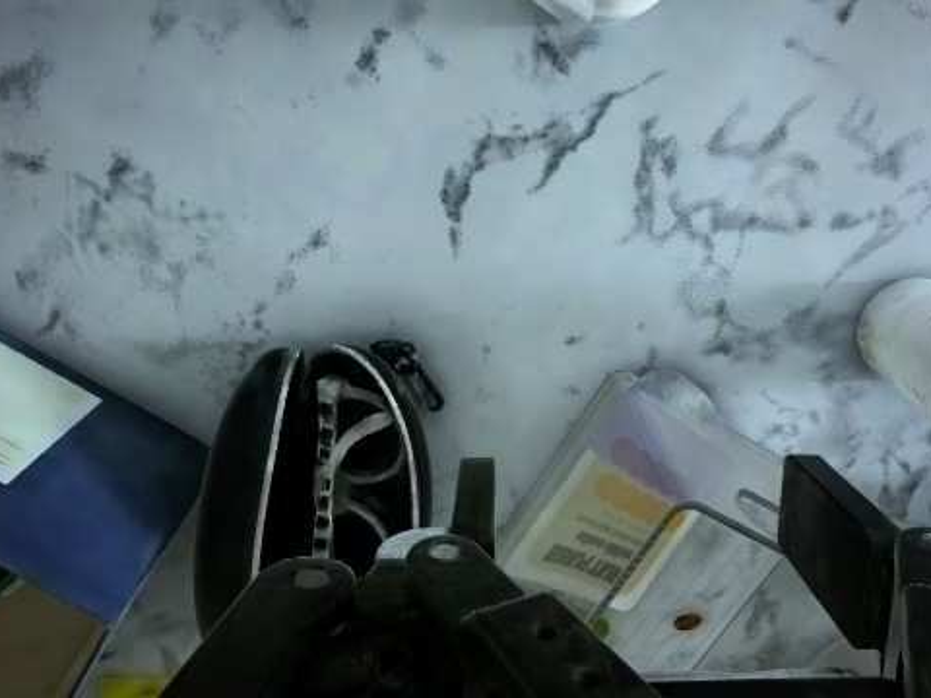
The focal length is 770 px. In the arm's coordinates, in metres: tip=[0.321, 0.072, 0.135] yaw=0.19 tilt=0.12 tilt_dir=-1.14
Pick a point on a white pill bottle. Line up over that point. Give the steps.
White pill bottle: at (906, 332)
Spot straight below the gripper: (545, 261)
Error right in the image ≈ 0.158 m
Error up in the image ≈ -0.023 m
Image right, in the arm's axes = (cos(yaw), sin(yaw)) = (cos(0.19), sin(0.19)) = (0.982, 0.189)
Image up, in the arm's axes = (-sin(yaw), cos(yaw)) = (-0.189, 0.982)
Move = error right * image right + error up * image up = 0.158 * (0.982, 0.189) + (-0.023) * (-0.189, 0.982) = (0.160, 0.007) m
Goal = tip + move = (0.321, 0.072) + (0.160, 0.007) = (0.481, 0.079) m
Distance to move = sqrt(0.160^2 + 0.007^2) = 0.160 m
Lined up already (within 0.02 m)? 0.160 >= 0.02, so no
